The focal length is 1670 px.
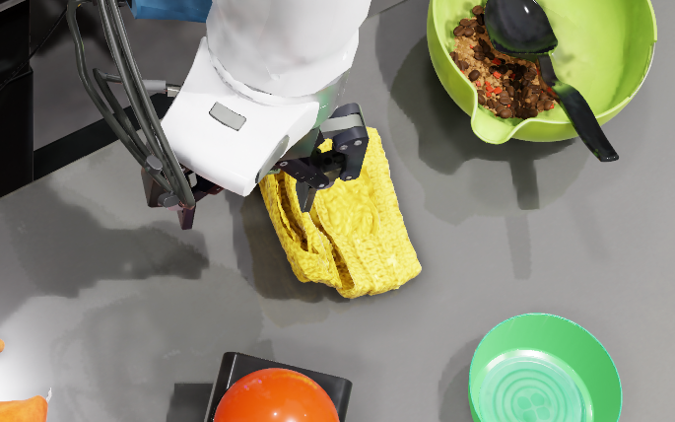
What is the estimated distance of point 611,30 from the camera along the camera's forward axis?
1.406 meters

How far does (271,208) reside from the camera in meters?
1.260

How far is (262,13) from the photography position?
88.0cm

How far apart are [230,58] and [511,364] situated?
46.2 centimetres

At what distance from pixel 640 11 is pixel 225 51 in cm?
54.1

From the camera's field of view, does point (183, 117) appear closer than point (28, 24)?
Yes

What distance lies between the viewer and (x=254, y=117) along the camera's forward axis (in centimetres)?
95.1

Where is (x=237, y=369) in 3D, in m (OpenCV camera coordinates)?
(-0.070, 0.112, 1.184)

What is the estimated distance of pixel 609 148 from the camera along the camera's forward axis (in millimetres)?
1266

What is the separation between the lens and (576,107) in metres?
1.300

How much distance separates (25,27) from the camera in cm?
177.7

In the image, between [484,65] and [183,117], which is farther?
[484,65]

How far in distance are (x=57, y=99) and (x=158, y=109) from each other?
6.64 inches

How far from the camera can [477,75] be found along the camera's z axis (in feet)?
4.546

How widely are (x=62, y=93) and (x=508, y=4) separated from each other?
1.081 metres

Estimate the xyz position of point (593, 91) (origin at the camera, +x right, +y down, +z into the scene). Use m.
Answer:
(0.215, -0.100, 1.398)

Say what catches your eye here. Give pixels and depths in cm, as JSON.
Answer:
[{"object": "black spoon", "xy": [506, 6], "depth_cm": 141.0}, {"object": "green container", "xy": [556, 363], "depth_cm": 130.8}]

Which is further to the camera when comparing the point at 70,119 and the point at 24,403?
the point at 70,119
